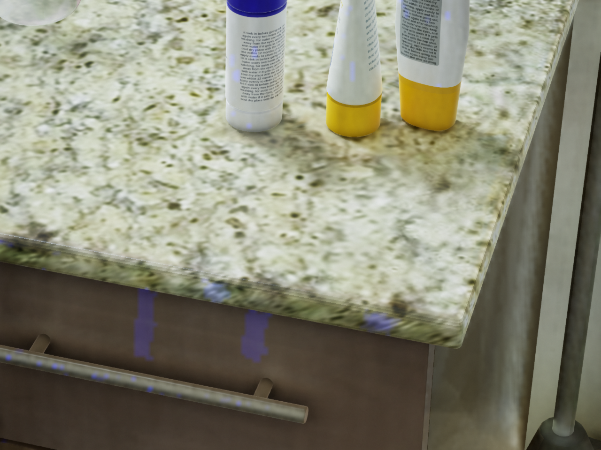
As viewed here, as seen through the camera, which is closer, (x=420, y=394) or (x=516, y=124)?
(x=420, y=394)

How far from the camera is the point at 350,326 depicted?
1.021 meters

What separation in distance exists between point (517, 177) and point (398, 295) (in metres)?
0.154

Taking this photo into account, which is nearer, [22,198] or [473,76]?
[22,198]

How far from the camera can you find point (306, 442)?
3.641 ft

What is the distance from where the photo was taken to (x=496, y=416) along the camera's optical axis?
1479mm

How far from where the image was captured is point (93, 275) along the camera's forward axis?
1052 millimetres

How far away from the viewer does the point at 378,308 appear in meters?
1.011

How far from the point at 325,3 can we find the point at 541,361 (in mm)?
576

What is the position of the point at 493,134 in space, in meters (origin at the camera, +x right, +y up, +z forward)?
(0.116, 0.055, 1.147)

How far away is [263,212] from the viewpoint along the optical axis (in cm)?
107.8

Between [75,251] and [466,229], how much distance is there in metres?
0.218

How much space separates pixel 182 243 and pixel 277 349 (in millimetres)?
83

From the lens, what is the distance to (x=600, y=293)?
1.675 metres

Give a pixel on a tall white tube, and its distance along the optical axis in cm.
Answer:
[348,67], 111.2 cm

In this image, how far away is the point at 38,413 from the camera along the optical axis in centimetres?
115.8

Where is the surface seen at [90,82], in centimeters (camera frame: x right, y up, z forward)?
(-13.1, 8.9, 118.7)

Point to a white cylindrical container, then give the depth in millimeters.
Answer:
[258, 111], 1134 millimeters

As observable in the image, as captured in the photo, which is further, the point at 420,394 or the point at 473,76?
the point at 473,76

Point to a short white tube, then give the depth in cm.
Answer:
[438, 69], 111.9 cm
